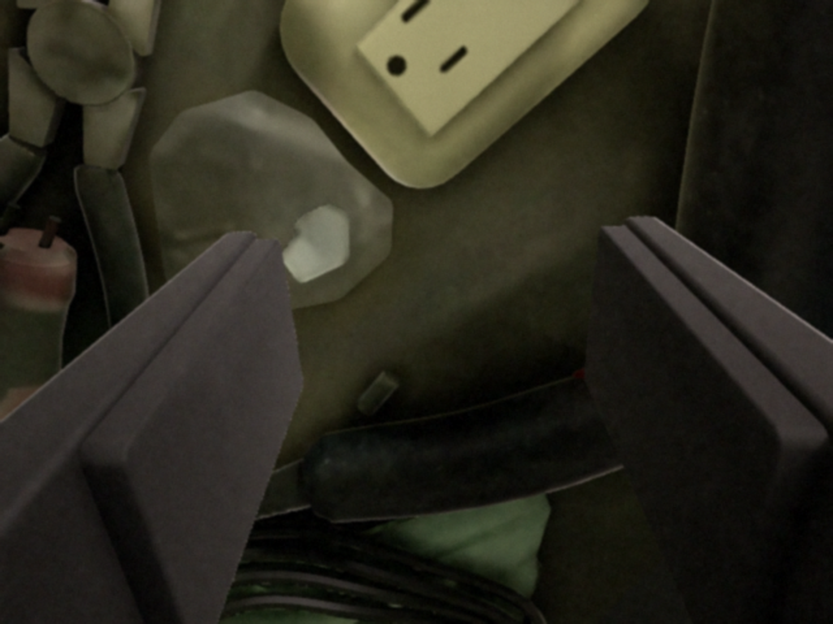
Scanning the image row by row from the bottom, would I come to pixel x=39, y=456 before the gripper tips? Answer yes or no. Yes
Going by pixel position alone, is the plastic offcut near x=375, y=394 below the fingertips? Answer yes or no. Yes
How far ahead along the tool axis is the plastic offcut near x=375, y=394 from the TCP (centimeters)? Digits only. 10.6
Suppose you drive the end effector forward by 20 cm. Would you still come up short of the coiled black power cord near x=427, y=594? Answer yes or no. No
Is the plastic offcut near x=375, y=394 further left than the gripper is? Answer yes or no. Yes
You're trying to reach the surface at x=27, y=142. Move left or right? left
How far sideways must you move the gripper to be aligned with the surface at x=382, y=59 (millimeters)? 13 to the left
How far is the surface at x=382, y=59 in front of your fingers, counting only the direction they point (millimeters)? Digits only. 80
